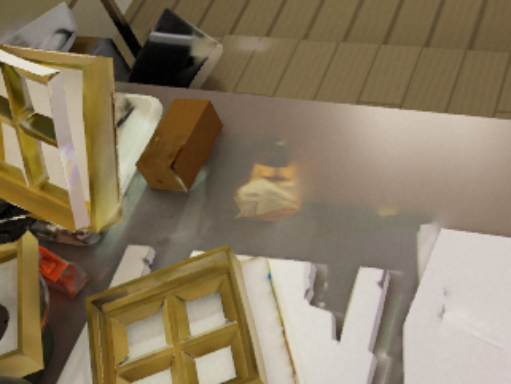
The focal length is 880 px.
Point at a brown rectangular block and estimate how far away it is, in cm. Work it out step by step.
Position in the image: (187, 129)
Endpoints: (155, 189), (208, 98)
Size in pixels = √((208 − 155)² + (189 − 98)²) = 105 px
True size ≈ 20.4 cm
Distance = focal length × true size ÷ size in pixels = 880 × 20.4 ÷ 105 = 171.0 cm
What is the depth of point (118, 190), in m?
1.390
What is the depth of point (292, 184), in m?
1.665
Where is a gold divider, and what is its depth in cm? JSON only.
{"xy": [13, 69], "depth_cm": 118.2}
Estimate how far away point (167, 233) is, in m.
1.654
